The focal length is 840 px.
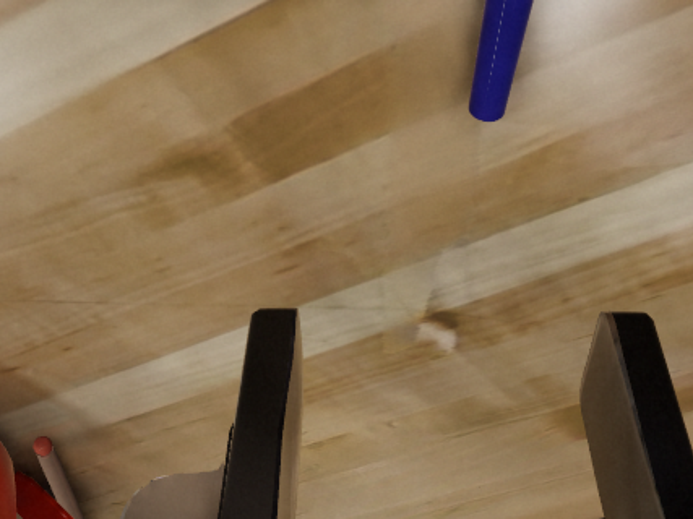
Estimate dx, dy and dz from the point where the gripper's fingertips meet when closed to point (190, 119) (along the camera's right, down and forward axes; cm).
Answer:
(-6.0, -5.3, 11.2)

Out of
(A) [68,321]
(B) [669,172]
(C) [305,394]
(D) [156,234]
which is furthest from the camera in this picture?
(C) [305,394]

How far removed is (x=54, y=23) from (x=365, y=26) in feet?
0.267

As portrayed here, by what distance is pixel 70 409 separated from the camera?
349mm

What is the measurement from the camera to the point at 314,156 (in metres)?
0.253

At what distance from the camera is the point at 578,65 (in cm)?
22.8

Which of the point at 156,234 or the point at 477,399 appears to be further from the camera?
the point at 477,399

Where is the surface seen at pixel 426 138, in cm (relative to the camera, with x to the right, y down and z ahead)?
(2.3, -3.5, 24.7)

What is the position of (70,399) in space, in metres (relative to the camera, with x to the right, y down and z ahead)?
(-0.111, 0.057, 0.345)

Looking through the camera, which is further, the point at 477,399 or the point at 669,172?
the point at 477,399

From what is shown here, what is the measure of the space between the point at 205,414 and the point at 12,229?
0.115 metres

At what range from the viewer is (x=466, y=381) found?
0.332 meters

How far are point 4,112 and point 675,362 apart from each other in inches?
9.86

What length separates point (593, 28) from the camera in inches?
8.67

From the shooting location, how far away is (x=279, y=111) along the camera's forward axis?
24.1 cm

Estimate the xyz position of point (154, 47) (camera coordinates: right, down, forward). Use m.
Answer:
(-0.051, -0.057, 0.228)

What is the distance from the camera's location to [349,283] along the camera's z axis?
29.2 centimetres

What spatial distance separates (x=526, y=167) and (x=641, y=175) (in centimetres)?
3.6

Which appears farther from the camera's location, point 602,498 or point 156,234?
point 156,234

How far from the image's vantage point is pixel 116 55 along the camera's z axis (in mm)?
230

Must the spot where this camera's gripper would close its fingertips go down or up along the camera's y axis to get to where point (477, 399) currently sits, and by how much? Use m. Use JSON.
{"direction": "down", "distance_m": 0.044}

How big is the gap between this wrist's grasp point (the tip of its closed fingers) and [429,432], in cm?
23.4

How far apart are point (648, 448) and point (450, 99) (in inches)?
5.92

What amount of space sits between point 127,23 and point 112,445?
20.8 centimetres

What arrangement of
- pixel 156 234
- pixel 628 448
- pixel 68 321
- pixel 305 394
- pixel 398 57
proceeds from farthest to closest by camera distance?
pixel 305 394 > pixel 68 321 > pixel 156 234 > pixel 398 57 > pixel 628 448

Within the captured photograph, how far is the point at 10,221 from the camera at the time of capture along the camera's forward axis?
27.4 centimetres

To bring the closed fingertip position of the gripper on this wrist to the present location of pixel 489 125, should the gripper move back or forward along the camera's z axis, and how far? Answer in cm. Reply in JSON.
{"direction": "forward", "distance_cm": 11.1}
